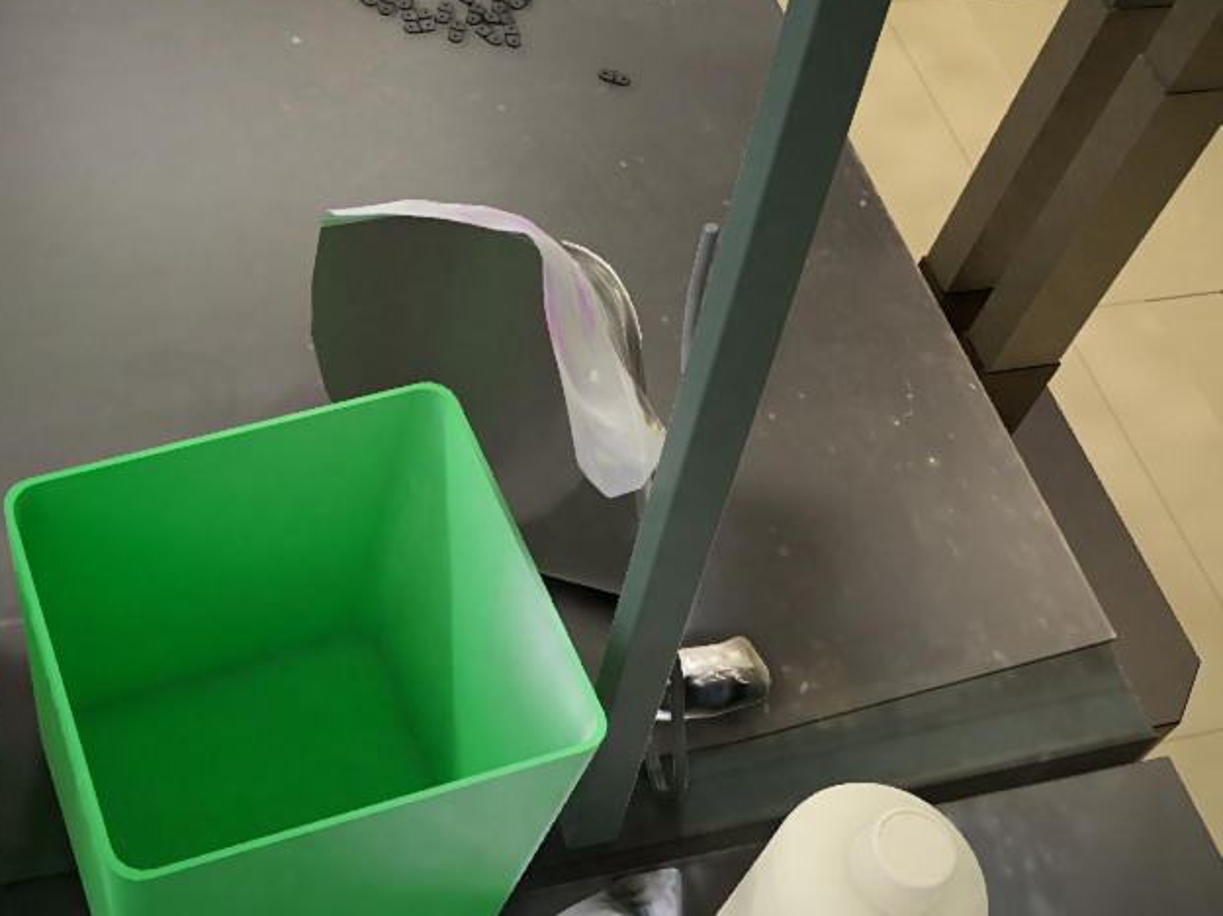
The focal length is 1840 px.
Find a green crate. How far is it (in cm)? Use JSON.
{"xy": [274, 750], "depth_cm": 93.2}
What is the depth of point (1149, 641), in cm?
197.3
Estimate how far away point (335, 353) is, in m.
0.932
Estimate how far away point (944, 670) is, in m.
1.035
